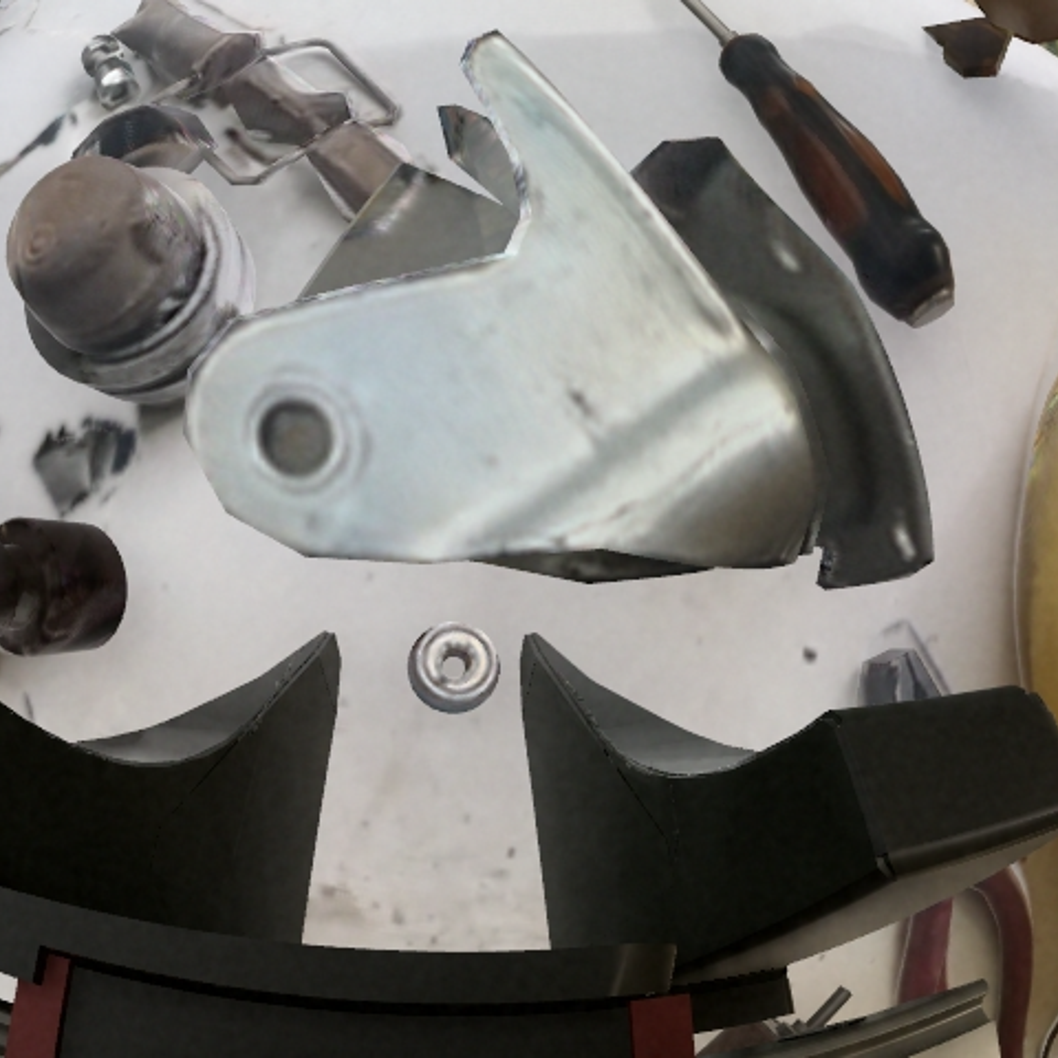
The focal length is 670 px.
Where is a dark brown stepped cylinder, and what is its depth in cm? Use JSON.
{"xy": [65, 589], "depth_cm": 12.8}
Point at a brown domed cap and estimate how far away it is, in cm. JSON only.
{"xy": [124, 217], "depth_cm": 11.4}
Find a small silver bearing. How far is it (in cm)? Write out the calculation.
Position in the image: (479, 653)
Endpoints: (408, 667), (500, 667)
Apparent size = 500 - 408 = 92 px
Real size ≈ 2.1 cm
Distance = focal length * real size / apparent size = 670 * 2.1 / 92 = 15.3 cm
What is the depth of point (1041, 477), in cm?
14.8
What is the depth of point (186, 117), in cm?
15.8
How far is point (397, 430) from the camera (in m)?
0.076
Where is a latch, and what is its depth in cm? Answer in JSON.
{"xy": [239, 65], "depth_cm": 16.9}
